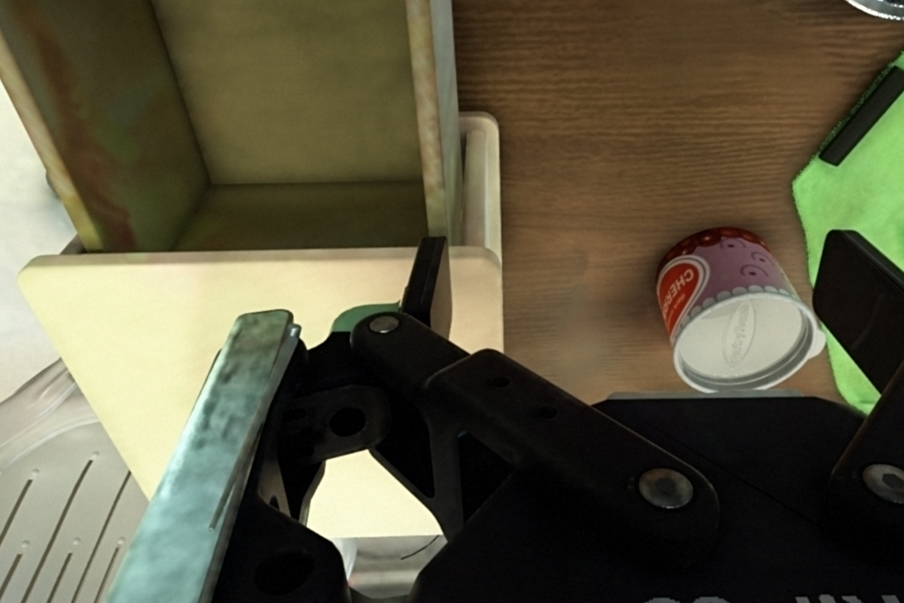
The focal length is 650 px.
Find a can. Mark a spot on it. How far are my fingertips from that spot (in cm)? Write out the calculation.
Where the fingertips would meet: at (625, 243), depth ≈ 17.0 cm
Can: at (697, 259), depth ≈ 31.0 cm
Forward = object depth − fingertip depth = 31.0 − 17.0 = 14.0 cm
Right of the fingertips ≈ 5.8 cm
Down from the fingertips ≈ 0.4 cm
Total distance = √(forward² + right² + down²) = √(14.0² + 5.8² + 0.4²) = 15.2 cm
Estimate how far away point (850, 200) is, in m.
0.31
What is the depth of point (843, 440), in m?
0.09
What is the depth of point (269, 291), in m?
0.20
